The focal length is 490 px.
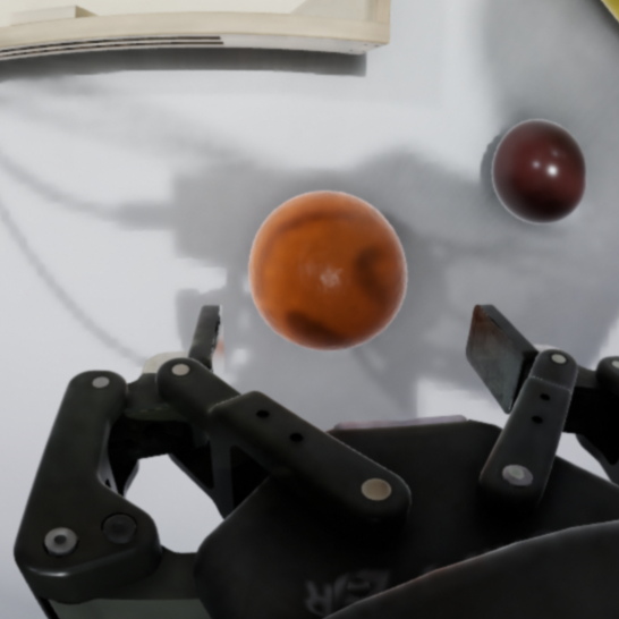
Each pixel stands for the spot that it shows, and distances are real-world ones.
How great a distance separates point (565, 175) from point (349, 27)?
0.394 feet

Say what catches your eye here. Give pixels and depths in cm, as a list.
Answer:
- plum (524,154): 20.6 cm
- orange fruit (338,257): 18.5 cm

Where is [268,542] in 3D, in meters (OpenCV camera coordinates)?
(-0.006, 0.037, 0.071)

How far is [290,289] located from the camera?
19.0 centimetres

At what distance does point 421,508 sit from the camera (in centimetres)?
7.8

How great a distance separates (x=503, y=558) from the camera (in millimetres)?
41

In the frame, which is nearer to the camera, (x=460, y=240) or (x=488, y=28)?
(x=488, y=28)

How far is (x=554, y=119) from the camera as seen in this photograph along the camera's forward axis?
9.26 inches

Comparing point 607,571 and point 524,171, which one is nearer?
point 607,571

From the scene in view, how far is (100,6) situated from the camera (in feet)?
0.604

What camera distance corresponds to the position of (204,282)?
0.839 feet

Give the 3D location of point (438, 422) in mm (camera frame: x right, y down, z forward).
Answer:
(28, 25, 102)

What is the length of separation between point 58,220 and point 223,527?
21.5cm

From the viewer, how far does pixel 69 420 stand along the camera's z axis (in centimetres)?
8.9

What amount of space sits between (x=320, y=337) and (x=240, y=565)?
136mm

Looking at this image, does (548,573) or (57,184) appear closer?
(548,573)

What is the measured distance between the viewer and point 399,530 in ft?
0.238

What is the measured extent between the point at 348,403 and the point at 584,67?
24.7cm
